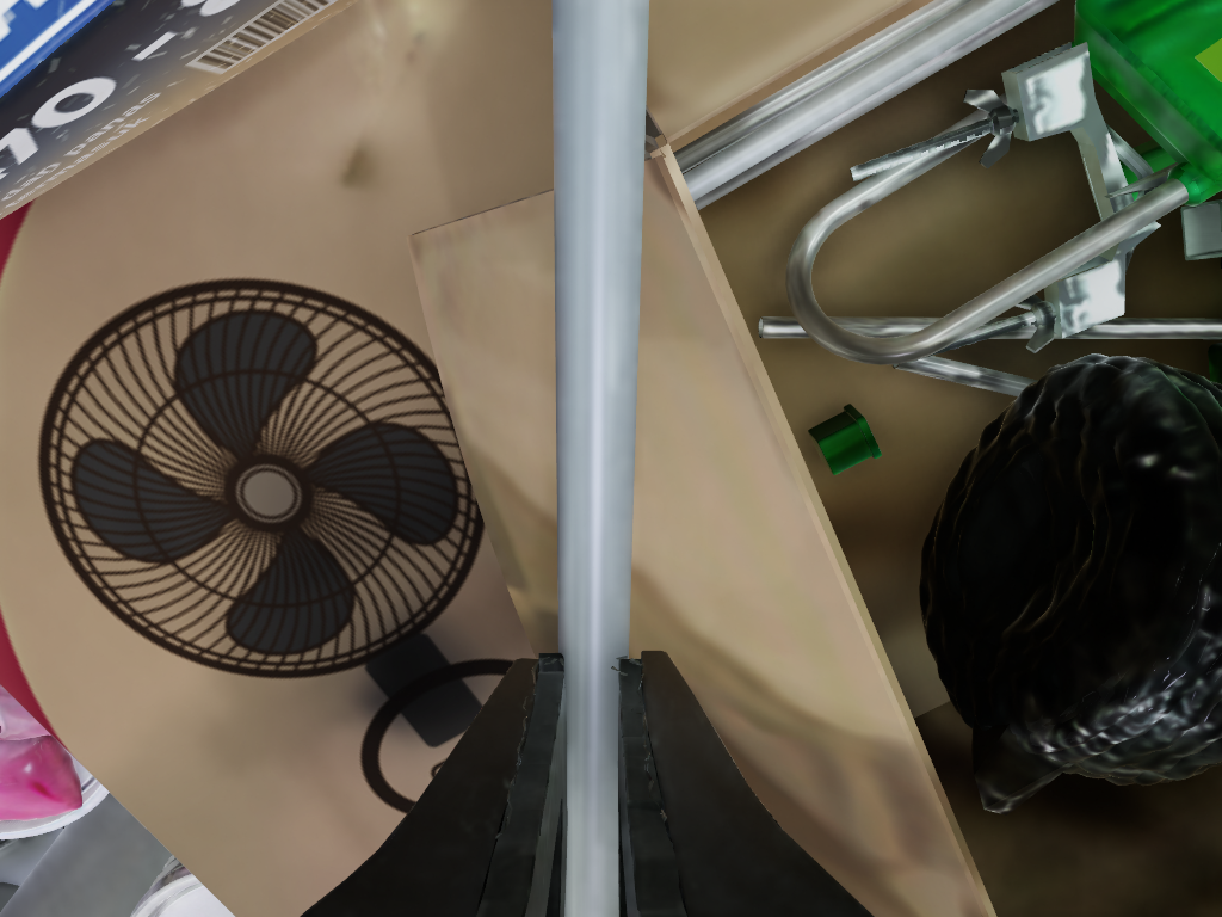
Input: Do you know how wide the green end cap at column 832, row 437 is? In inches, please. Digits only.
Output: 0.7
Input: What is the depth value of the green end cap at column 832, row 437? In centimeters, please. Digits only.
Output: 27.3
